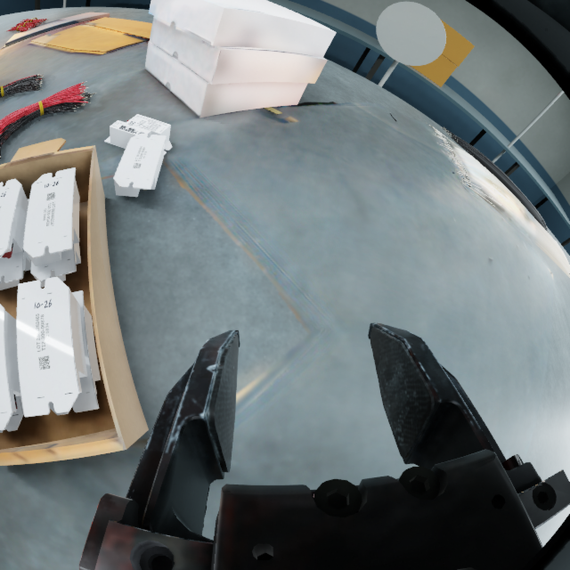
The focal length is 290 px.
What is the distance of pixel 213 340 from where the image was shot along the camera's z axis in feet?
0.28

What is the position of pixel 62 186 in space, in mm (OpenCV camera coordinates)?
(-173, -77, 165)

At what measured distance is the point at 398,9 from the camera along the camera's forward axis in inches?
36.40

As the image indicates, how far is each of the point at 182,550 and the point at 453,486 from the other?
0.03m

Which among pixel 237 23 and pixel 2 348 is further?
pixel 237 23

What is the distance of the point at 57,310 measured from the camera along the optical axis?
0.13 metres

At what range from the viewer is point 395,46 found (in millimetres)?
1119

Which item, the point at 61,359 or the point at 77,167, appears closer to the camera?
the point at 61,359

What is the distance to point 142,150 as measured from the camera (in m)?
0.24

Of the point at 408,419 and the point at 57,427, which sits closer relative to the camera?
the point at 408,419

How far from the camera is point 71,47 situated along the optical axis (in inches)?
13.45

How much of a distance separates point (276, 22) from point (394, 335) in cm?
41.2

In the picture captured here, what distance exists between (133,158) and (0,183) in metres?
0.14

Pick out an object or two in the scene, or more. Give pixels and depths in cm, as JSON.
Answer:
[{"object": "white carton", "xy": [198, 52], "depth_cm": 27.9}]

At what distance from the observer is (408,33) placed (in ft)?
3.33

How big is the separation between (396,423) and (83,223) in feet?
0.91

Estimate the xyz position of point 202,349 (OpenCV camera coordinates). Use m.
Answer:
(-0.022, 0.017, 0.074)

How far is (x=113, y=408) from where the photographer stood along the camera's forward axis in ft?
0.38
